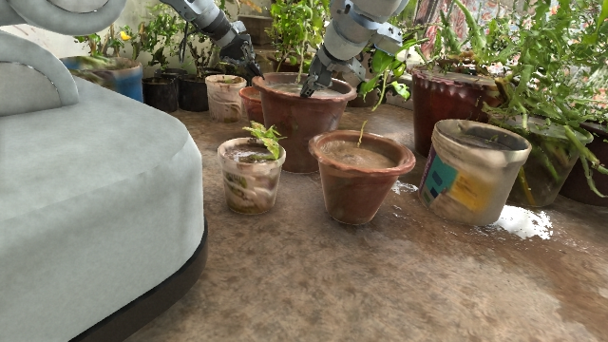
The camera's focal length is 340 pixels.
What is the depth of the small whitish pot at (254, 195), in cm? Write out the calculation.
Physical size ≈ 19.2 cm
Edge pixels: (237, 211), (259, 121)
Size in the image = sqrt((259 - 237)^2 + (211 - 121)^2) = 93 px
Depth = focal length * physical size / size in the image = 340 * 19.2 / 93 = 70.2 cm
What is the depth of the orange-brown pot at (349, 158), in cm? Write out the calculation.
Physical size ≈ 19.3 cm
Edge pixels: (313, 136), (386, 196)
Size in the image = sqrt((386 - 313)^2 + (196 - 136)^2) = 94 px
Depth = focal length * physical size / size in the image = 340 * 19.3 / 94 = 69.8 cm
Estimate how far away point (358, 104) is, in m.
1.553
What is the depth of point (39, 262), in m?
0.291
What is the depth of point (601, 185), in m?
0.893
